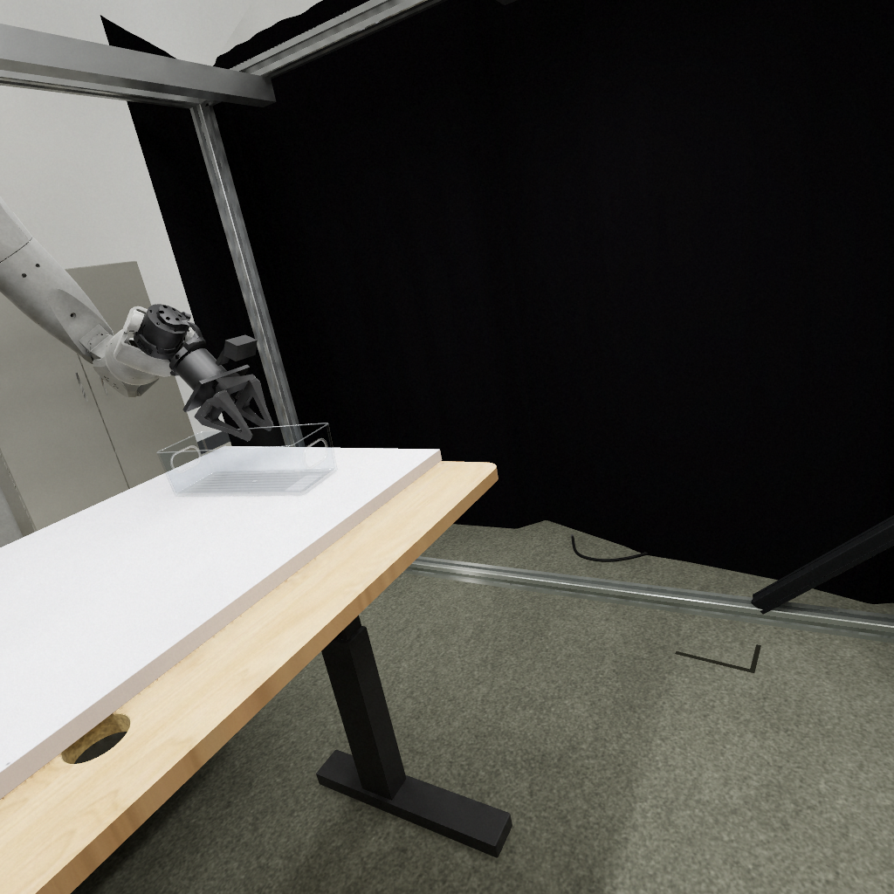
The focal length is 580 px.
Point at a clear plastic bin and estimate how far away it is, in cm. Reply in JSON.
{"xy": [302, 446], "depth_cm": 78.8}
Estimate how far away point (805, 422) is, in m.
1.34
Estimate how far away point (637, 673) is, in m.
1.29
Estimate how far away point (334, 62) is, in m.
1.74
